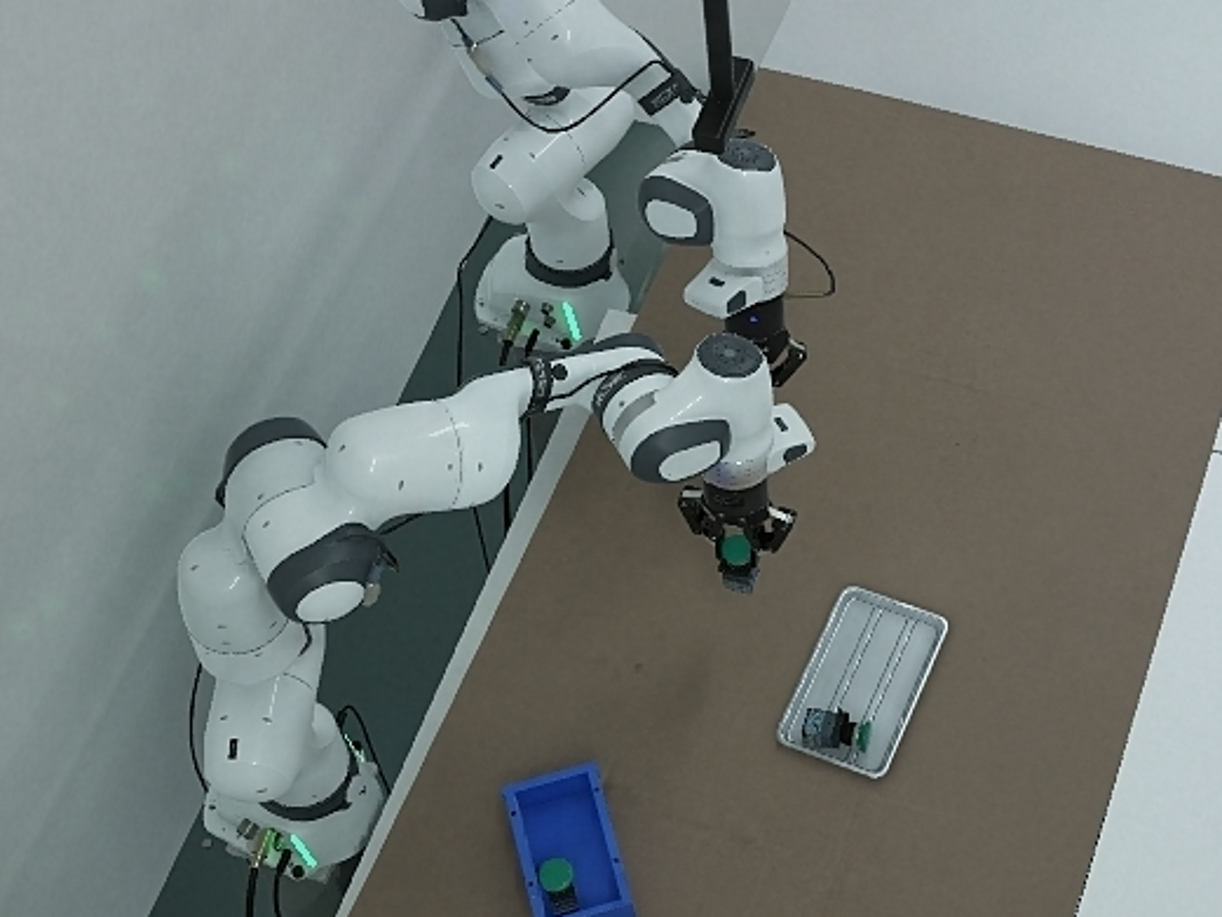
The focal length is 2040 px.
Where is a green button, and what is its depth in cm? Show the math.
Location: (829, 725)
Opposite edges: (802, 724), (872, 732)
Apparent span = √((872 - 802)² + (732 - 724)²) = 70 px
True span ≈ 8.5 cm
Depth = focal length × true span / apparent span = 2040 × 8.5 / 70 = 247.7 cm
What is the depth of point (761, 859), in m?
2.392
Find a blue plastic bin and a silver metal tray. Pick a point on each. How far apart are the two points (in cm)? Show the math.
Blue plastic bin: at (568, 810), depth ≈ 243.1 cm
Silver metal tray: at (894, 650), depth ≈ 252.5 cm
Difference in the image plane ≈ 43.6 cm
Depth difference = 252.5 - 243.1 = 9.4 cm
Total distance = √(difference in the image plane² + depth difference²) = √(43.6² + 9.4²) = 44.6 cm
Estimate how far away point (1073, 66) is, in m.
3.034
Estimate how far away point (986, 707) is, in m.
2.483
